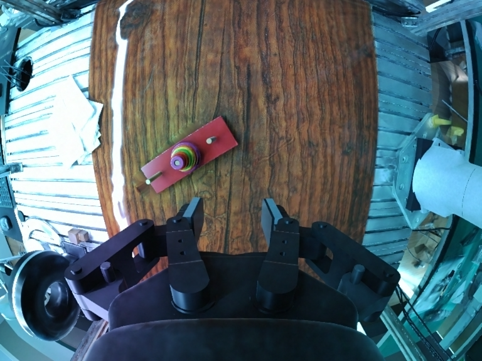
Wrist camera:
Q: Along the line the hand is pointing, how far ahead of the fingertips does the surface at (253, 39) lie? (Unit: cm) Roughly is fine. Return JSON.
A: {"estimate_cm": 23}
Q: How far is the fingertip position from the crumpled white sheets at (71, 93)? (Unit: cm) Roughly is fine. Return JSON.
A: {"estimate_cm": 44}
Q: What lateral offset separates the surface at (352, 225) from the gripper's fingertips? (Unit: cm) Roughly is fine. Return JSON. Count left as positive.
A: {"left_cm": -27}
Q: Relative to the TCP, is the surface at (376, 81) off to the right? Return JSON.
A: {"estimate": true}
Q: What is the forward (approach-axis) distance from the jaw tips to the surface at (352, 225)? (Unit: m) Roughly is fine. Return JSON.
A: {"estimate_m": 0.23}
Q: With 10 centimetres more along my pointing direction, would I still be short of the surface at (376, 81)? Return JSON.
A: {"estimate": true}
